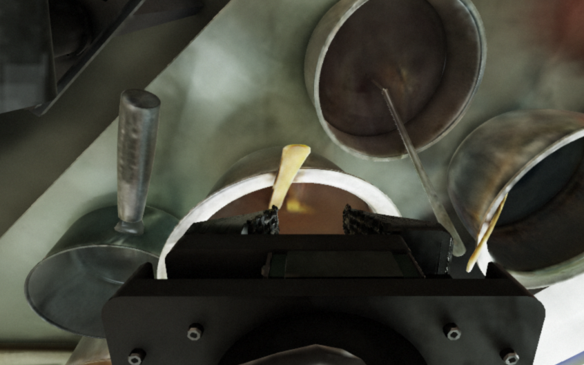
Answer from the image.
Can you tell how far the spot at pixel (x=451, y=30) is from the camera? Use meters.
about 0.278 m
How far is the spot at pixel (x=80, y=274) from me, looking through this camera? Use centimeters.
about 45.1 cm
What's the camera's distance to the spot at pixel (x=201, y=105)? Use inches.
about 13.3 in
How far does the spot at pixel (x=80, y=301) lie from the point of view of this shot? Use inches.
about 17.2 in
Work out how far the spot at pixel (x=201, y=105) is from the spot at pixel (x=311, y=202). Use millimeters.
about 178 mm
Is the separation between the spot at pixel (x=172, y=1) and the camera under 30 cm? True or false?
false
